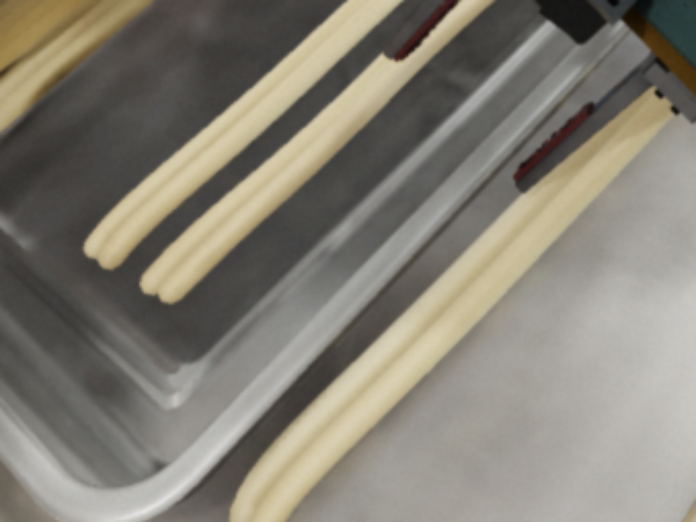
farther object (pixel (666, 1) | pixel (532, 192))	Pixel (532, 192).
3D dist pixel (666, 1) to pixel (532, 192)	9.4 centimetres.
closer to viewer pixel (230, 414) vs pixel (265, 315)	Pixel (230, 414).
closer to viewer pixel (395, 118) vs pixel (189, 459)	Pixel (189, 459).
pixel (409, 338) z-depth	34.5 centimetres.
